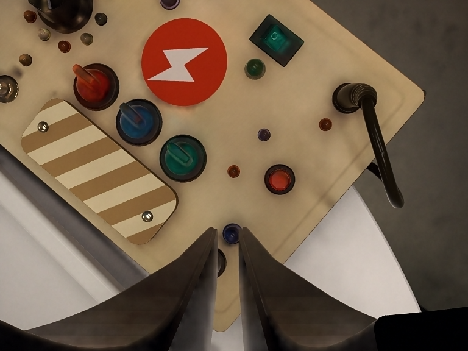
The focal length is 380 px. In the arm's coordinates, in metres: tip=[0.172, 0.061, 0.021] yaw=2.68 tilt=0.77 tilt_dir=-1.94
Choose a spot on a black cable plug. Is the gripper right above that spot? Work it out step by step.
Black cable plug: at (362, 91)
Going straight down, the gripper lands at: (241, 213)
Gap right in the image ≈ 0.048 m
Gap up in the image ≈ 0.052 m
Image right, in the arm's axes = (cos(yaw), sin(yaw)) = (cos(2.68), sin(2.68)) = (-0.895, 0.445)
Image up, in the arm's axes = (-sin(yaw), cos(yaw)) = (-0.445, -0.895)
Move = gap right × image right + gap up × image up = 0.048 × (-0.895, 0.445) + 0.052 × (-0.445, -0.895) = (-0.066, -0.025) m
New position = tip + move = (0.172, 0.061) + (-0.066, -0.025) = (0.106, 0.036) m
Length of the move = √((-0.066)² + (-0.025)²) = 0.071 m
Lined up (within 0.02 m)? 0.071 ≥ 0.02, so no
